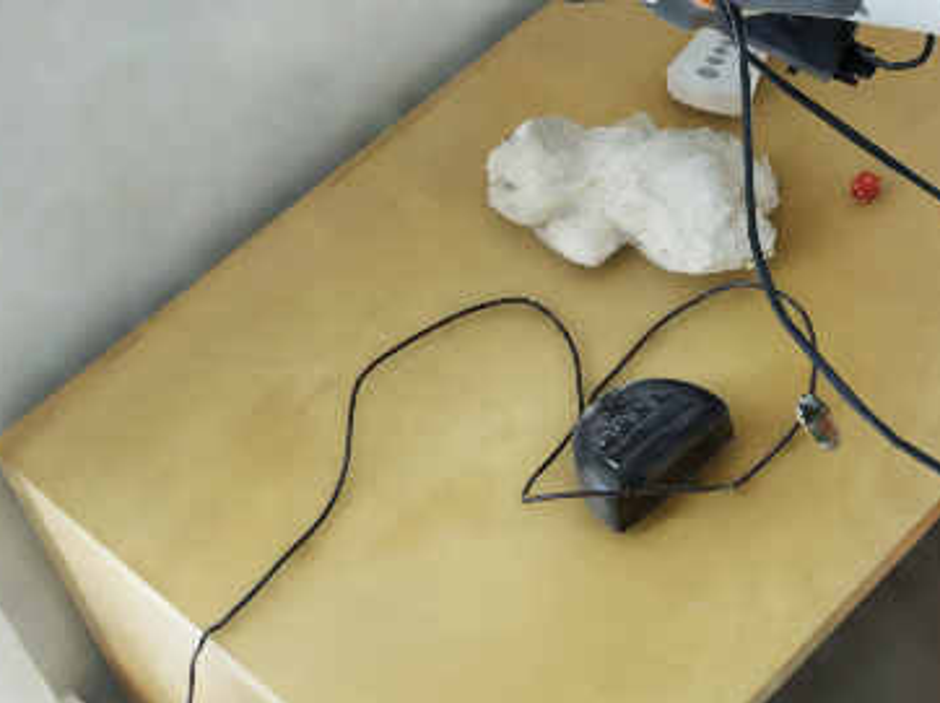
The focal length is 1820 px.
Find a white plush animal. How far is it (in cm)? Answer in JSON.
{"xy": [637, 198], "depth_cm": 115.5}
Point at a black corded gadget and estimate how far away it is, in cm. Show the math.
Location: (634, 416)
Edges: (571, 437), (734, 427)
Size in the image = sqrt((734 - 571)^2 + (437 - 427)^2) = 163 px
Real size: about 9.9 cm
Distance = focal length * real size / size in the image = 1820 * 9.9 / 163 = 110.5 cm
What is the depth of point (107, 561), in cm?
113.6
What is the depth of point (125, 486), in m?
1.142
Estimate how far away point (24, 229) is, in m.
1.123
